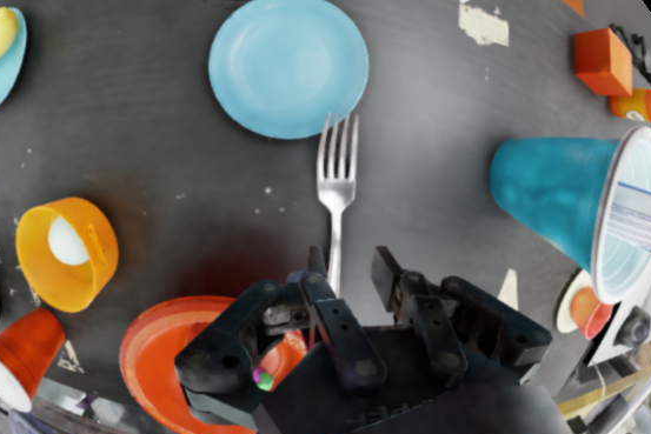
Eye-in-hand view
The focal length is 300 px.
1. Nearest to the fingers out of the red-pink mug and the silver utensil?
The silver utensil
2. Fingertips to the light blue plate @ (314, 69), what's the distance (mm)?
Approximately 122 mm
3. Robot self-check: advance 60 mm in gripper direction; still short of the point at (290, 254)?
No
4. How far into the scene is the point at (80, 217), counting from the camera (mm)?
Approximately 173 mm
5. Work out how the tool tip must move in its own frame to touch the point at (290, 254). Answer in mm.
33 mm to the left, then 14 mm down, then 40 mm forward
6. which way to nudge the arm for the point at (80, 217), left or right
Left
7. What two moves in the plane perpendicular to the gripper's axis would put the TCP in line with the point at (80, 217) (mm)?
179 mm to the left, then 27 mm up
